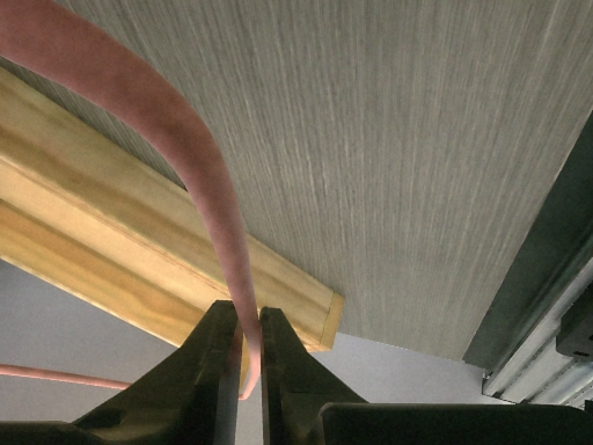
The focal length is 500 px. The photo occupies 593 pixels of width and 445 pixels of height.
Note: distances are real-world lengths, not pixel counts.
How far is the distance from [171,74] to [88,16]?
2.00 inches

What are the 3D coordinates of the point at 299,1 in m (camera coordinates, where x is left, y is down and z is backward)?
(-0.001, -0.098, -0.222)

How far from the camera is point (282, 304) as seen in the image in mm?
423

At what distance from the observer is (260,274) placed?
1.364ft

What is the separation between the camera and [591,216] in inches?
11.42

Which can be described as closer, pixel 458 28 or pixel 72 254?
pixel 458 28

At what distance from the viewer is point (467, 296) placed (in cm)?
40.2

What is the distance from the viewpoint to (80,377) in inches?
9.85

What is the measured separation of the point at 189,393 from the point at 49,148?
0.298 meters

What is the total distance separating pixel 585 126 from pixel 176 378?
23.7cm

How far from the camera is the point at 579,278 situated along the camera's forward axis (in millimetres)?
332

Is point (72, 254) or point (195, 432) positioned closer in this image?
point (195, 432)

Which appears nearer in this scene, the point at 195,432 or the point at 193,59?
the point at 195,432

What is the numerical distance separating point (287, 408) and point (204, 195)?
0.046 metres

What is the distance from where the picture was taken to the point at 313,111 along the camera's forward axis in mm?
277

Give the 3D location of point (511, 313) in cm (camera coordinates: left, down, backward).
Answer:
(-18.0, 7.6, -41.8)

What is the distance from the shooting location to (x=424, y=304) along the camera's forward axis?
436mm

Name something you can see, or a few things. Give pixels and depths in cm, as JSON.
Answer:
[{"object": "thin pink hanger", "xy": [193, 155], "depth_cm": 3.8}]
